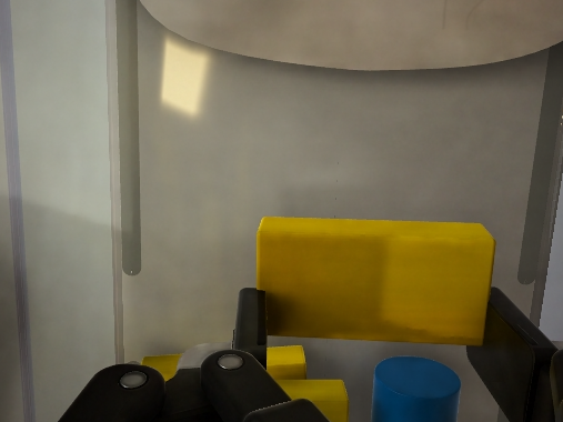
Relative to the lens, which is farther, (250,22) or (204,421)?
(250,22)

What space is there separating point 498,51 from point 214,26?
0.091 meters

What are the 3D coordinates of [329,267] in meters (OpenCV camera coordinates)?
(0.012, 0.014, 0.153)

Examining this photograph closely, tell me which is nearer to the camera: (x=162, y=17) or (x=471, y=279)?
(x=471, y=279)

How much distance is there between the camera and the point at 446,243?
0.491ft

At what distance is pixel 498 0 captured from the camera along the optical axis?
0.612 ft

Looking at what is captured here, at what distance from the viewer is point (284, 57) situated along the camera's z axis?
0.194m

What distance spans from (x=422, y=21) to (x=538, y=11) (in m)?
0.035

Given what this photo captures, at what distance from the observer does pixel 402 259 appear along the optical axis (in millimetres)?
151

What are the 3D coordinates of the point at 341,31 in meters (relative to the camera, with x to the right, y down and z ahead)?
(0.019, -0.057, 0.191)

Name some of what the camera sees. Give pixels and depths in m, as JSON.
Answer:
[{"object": "yellow block", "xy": [418, 289], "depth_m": 0.153}]

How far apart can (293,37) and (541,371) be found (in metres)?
0.121

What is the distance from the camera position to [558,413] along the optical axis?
10.6 centimetres

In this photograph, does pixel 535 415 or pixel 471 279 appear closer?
pixel 535 415

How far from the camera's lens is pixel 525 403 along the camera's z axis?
132mm

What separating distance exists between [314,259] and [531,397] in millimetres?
58

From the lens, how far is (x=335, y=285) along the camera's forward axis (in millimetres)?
155

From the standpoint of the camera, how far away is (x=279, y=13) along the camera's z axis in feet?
0.622
